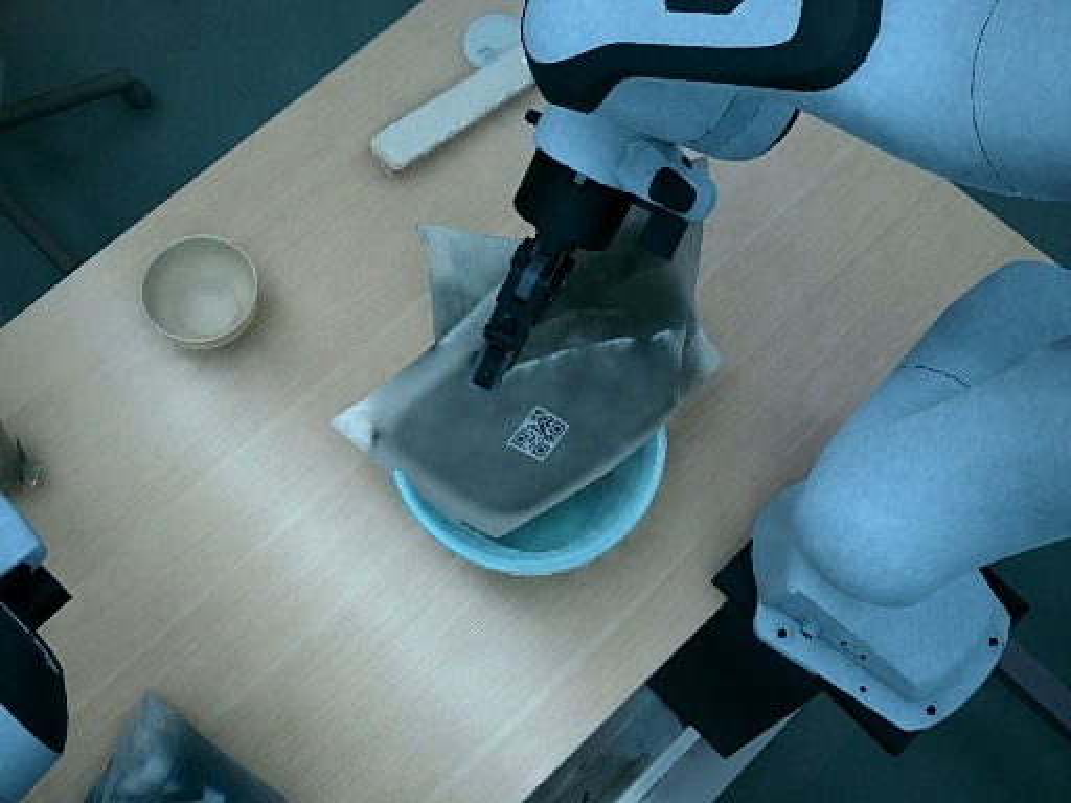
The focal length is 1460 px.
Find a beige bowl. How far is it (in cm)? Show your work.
Location: (224, 295)
Edge pixels: (160, 332), (242, 249)
Size in pixels = √((242 - 160)² + (332 - 249)²) = 117 px
True size ≈ 10.1 cm
Depth = focal length × true size / size in pixels = 1460 × 10.1 / 117 = 126.0 cm
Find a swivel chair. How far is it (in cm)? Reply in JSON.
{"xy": [116, 80], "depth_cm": 211.3}
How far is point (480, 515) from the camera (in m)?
1.169
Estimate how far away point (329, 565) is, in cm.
121.8
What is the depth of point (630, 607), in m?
1.217
